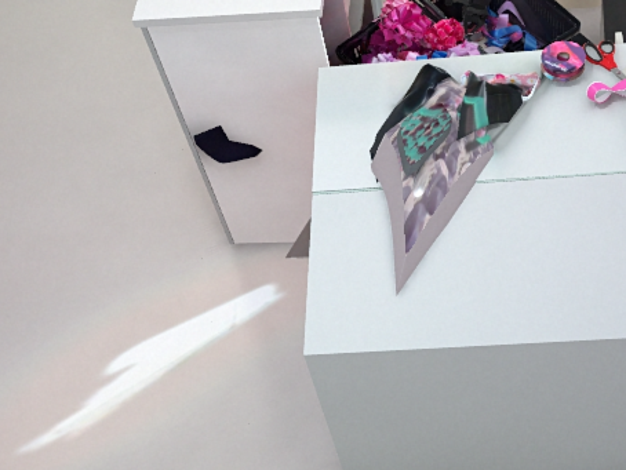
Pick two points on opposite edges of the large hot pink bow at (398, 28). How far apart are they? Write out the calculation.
Real size ≈ 12.3 cm
Endpoints: (384, 38), (420, 13)
Size in pixels = √((420 - 384)² + (38 - 13)²) = 44 px
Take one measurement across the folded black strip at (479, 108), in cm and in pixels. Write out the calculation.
Real size ≈ 13.1 cm
Endpoints: (462, 104), (512, 117)
Size in pixels = √((512 - 462)² + (117 - 104)²) = 52 px
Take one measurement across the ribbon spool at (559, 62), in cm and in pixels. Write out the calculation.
Real size ≈ 10.3 cm
Endpoints: (542, 62), (584, 62)
Size in pixels = 584 - 542 = 42 px
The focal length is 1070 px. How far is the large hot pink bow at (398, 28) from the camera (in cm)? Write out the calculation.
Distance = focal length × real size / size in pixels = 1070 × 12.3 / 44 = 299.1 cm
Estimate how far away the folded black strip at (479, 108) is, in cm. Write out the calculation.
Distance = focal length × real size / size in pixels = 1070 × 13.1 / 52 = 269.6 cm
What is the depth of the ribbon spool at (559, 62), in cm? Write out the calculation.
Distance = focal length × real size / size in pixels = 1070 × 10.3 / 42 = 262.4 cm
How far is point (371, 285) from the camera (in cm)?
241.9
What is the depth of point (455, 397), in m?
2.497
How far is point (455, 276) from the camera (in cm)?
240.4
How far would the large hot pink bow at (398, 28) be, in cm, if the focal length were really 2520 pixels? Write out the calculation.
Distance = focal length × real size / size in pixels = 2520 × 12.3 / 44 = 704.5 cm
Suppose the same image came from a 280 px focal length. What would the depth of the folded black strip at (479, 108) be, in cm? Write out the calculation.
Distance = focal length × real size / size in pixels = 280 × 13.1 / 52 = 70.5 cm
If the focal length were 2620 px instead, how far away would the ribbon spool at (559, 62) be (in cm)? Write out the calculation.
Distance = focal length × real size / size in pixels = 2620 × 10.3 / 42 = 642.5 cm
